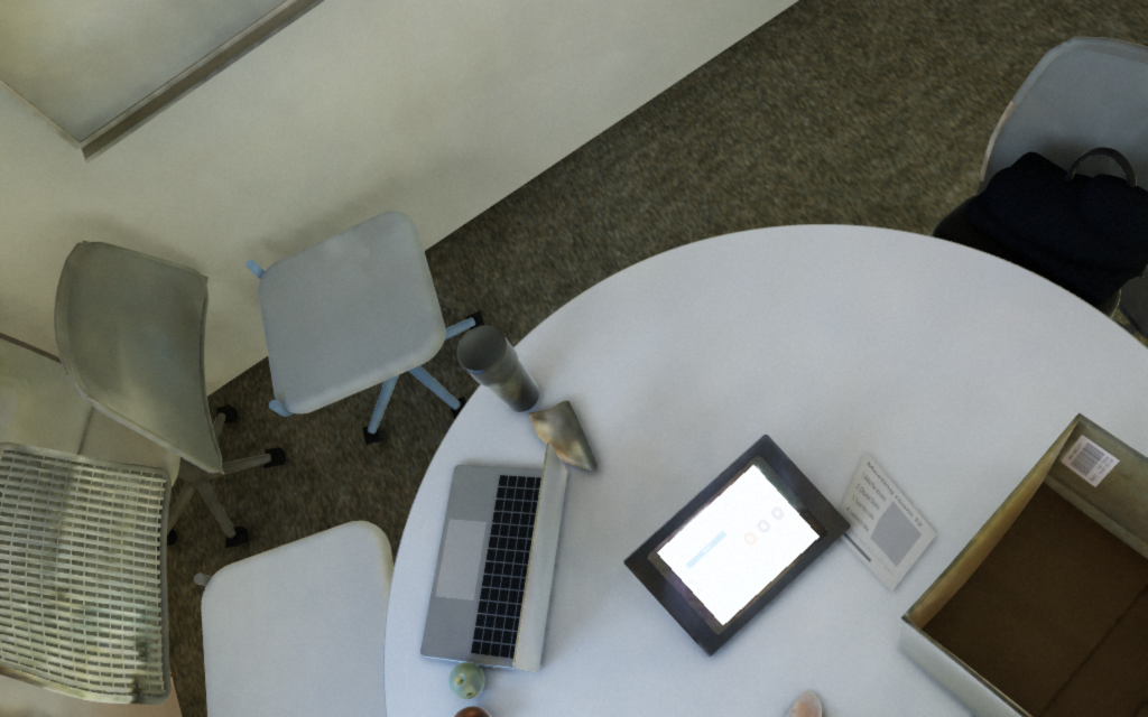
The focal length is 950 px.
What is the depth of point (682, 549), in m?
1.47
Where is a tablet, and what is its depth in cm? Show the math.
Position in the image: (719, 532)
Opposite edges: (665, 609), (809, 479)
Size in pixels = √((809 - 665)² + (609 - 479)²) = 194 px
Physical size ≈ 30.1 cm
Distance = focal length · physical size / size in pixels = 950 · 30.1 / 194 = 147.4 cm
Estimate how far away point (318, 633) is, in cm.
197.3
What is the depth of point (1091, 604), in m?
1.36
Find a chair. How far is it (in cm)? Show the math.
Position in the image: (102, 565)
Opposite edges: (85, 456), (85, 700)
Size in pixels = 700 - 456 = 244 px
Physical size ≈ 51.4 cm
Distance = focal length · physical size / size in pixels = 950 · 51.4 / 244 = 200.1 cm
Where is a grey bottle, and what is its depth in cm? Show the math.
Position in the image: (478, 346)
Opposite edges: (484, 385), (516, 353)
Size in pixels = √((516 - 484)² + (385 - 353)²) = 45 px
Physical size ≈ 7.7 cm
Distance = focal length · physical size / size in pixels = 950 · 7.7 / 45 = 162.6 cm
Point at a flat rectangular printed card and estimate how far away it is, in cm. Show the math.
Position in the image: (894, 525)
Opposite edges: (848, 489), (915, 560)
Size in pixels = √((915 - 848)² + (560 - 489)²) = 98 px
Physical size ≈ 14.6 cm
Distance = focal length · physical size / size in pixels = 950 · 14.6 / 98 = 141.5 cm
